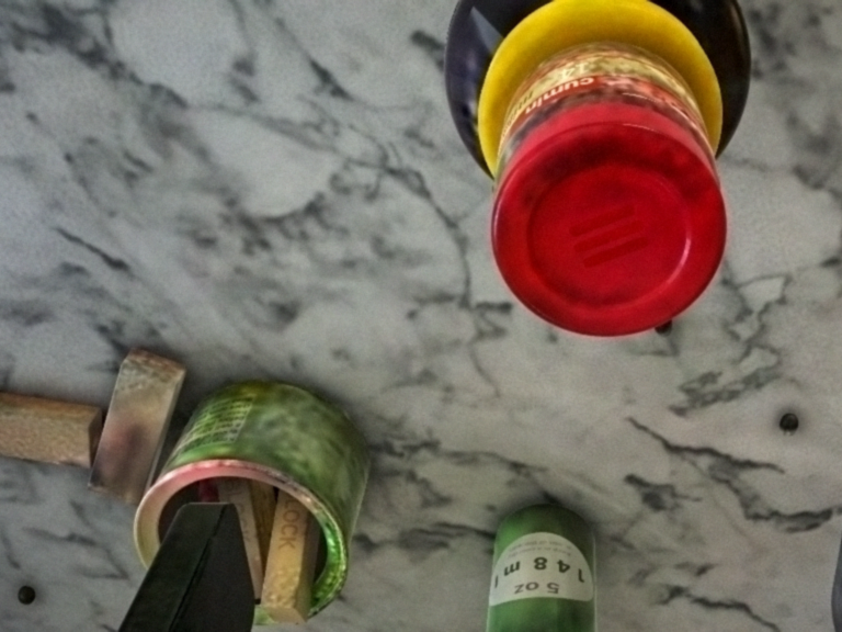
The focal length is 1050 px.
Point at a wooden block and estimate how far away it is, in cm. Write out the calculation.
Location: (137, 407)
Edges: (106, 417), (165, 436)
Span in the image = √((165 − 106)² + (436 − 417)²) = 62 px
Real span ≈ 2.6 cm
Depth = focal length × real span ÷ span in the image = 1050 × 2.6 ÷ 62 = 44.0 cm
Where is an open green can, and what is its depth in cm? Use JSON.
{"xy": [272, 442], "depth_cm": 43.0}
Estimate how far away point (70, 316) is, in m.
0.45
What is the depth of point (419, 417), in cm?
47.5
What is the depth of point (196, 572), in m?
0.13
